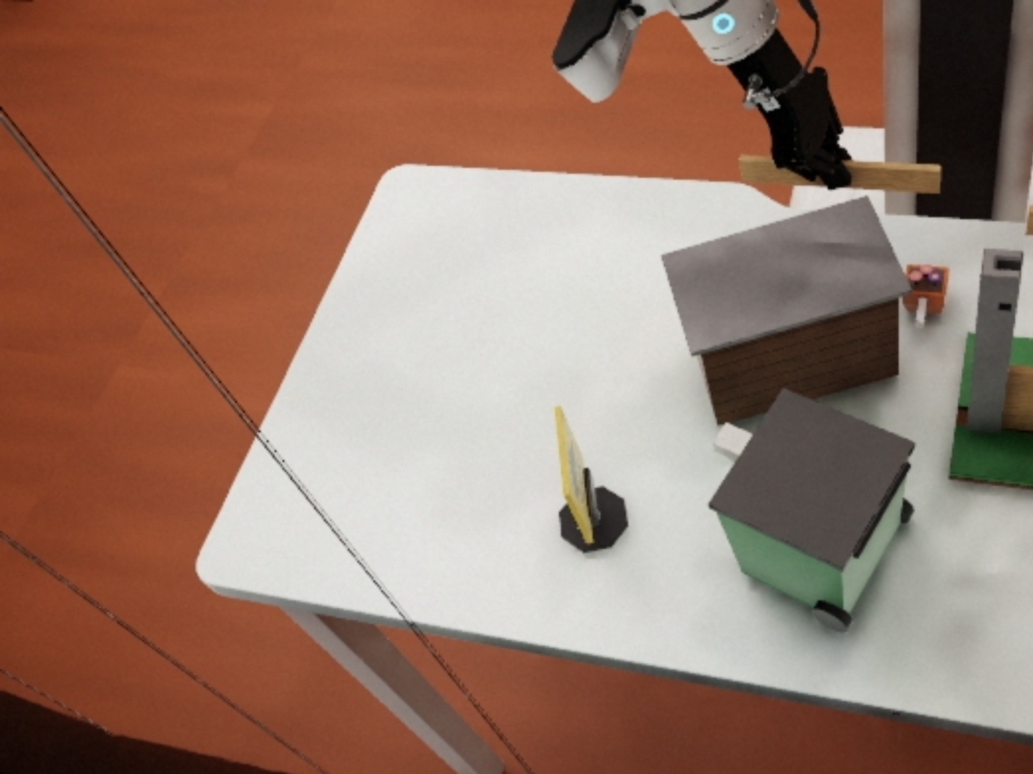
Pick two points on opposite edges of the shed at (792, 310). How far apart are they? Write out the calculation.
Actual size: about 17.6 cm
Edge pixels: (685, 341), (906, 278)
Apparent size = sqrt((906 - 685)^2 + (341 - 278)^2) = 230 px
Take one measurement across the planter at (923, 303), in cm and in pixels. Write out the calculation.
Actual size: about 5.7 cm
Edge pixels: (921, 327), (928, 264)
Apparent size = sqrt((928 - 921)^2 + (327 - 264)^2) = 63 px
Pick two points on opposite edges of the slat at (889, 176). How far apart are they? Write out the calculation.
Actual size: about 6.4 cm
Edge pixels: (851, 174), (939, 179)
Apparent size = sqrt((939 - 851)^2 + (179 - 174)^2) = 88 px
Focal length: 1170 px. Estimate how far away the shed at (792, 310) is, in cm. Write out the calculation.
Distance from the camera = focal length * actual size / apparent size = 1170 * 17.6 / 230 = 89.5 cm
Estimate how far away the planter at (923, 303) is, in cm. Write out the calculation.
Distance from the camera = focal length * actual size / apparent size = 1170 * 5.7 / 63 = 105.9 cm
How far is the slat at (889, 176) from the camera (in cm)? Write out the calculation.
Distance from the camera = focal length * actual size / apparent size = 1170 * 6.4 / 88 = 85.1 cm
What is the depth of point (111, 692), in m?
1.816
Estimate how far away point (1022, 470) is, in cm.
91.1
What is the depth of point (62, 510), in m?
2.035
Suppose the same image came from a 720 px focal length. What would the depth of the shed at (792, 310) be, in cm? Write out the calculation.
Distance from the camera = focal length * actual size / apparent size = 720 * 17.6 / 230 = 55.1 cm
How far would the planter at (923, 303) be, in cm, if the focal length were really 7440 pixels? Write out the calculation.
Distance from the camera = focal length * actual size / apparent size = 7440 * 5.7 / 63 = 673.1 cm
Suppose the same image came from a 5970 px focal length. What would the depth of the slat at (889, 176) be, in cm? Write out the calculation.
Distance from the camera = focal length * actual size / apparent size = 5970 * 6.4 / 88 = 434.2 cm
